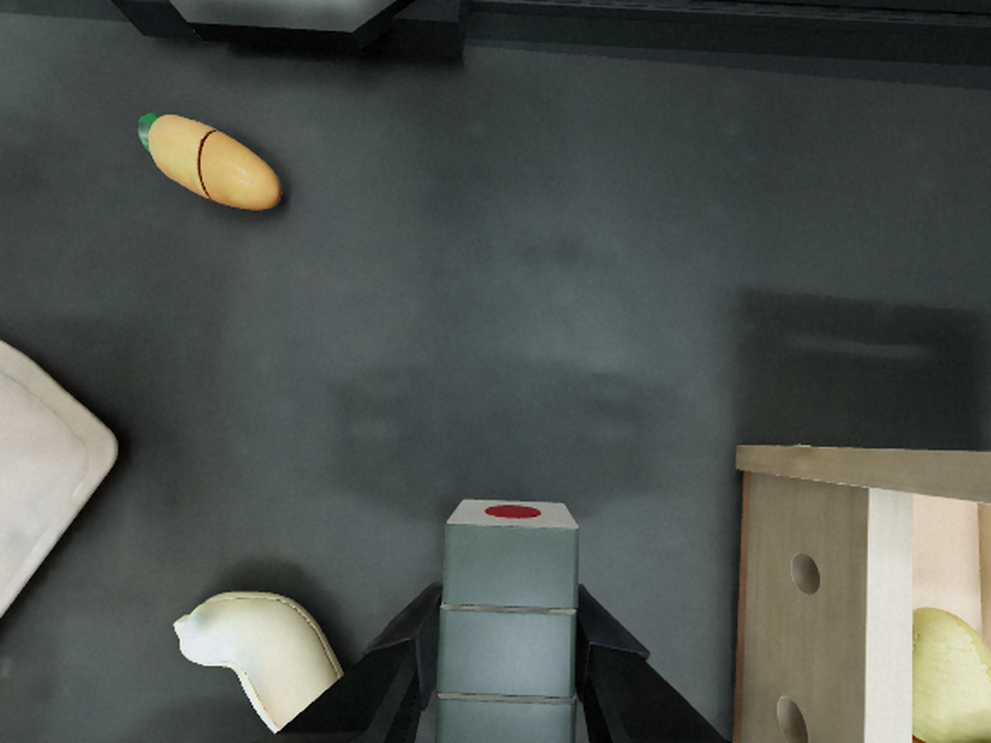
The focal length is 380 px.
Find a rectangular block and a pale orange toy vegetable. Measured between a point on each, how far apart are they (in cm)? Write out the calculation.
Rectangular block: pixel (533, 639), depth ~ 10.2 cm
Pale orange toy vegetable: pixel (182, 156), depth ~ 18.3 cm
Offset in the image plane ~ 24.2 cm
Depth offset = 18.3 - 10.2 = 8.1 cm
Straight-line distance = sqrt(offset in the image plane**2 + depth offset**2) = sqrt(24.2**2 + 8.1**2) = 25.5 cm
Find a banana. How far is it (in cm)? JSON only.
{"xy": [281, 637], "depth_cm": 16.0}
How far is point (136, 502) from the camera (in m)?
0.19
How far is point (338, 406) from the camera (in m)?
0.20
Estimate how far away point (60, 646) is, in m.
0.19
